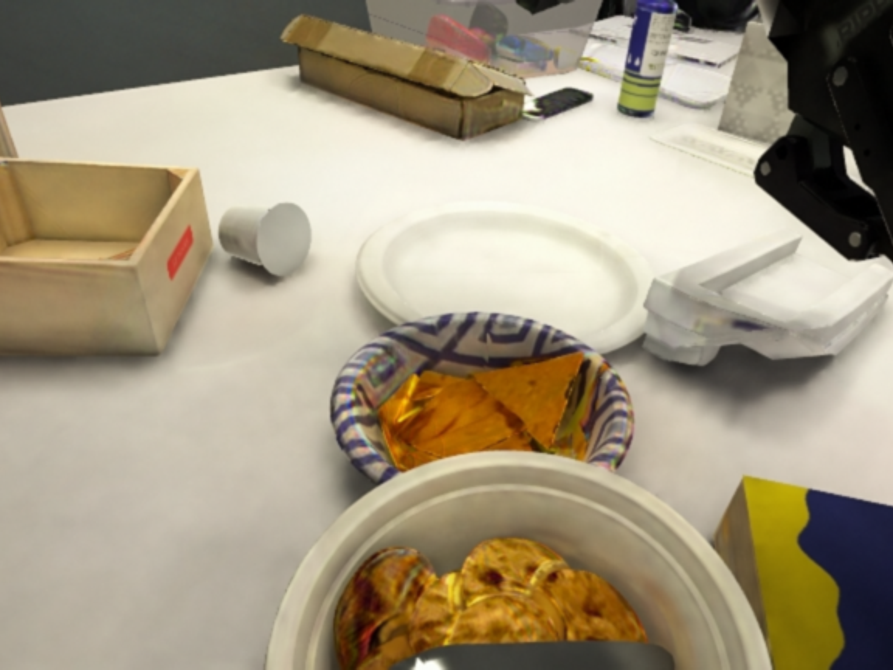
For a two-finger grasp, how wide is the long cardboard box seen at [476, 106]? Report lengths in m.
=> 0.087 m
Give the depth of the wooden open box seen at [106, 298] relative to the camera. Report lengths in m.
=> 0.351 m
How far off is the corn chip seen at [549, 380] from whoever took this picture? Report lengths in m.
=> 0.353 m
